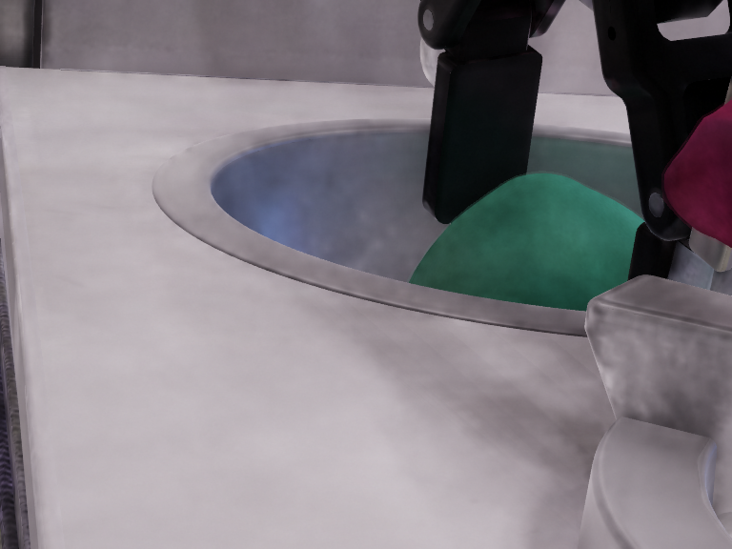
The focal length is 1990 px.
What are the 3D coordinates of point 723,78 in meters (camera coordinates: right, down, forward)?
(0.064, -0.035, 0.354)

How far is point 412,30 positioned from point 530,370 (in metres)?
0.223

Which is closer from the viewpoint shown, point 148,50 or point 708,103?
point 708,103

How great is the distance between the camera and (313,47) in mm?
502

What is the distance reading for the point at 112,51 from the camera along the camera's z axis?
1.615 ft

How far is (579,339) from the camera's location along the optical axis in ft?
1.028

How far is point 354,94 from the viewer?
0.491 m

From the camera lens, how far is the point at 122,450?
0.252 metres

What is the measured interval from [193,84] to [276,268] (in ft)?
0.527

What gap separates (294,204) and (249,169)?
0.020 meters

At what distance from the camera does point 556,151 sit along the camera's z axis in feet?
1.521

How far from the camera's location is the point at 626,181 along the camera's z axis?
462mm

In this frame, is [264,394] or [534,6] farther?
[534,6]

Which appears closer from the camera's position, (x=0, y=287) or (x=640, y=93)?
(x=640, y=93)

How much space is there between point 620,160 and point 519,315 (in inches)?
5.92

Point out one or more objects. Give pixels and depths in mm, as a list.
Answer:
- toy sink basin (294,194): 437 mm

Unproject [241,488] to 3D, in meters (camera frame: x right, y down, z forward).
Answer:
(-0.015, 0.026, 0.243)

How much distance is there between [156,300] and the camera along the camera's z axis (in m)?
0.314
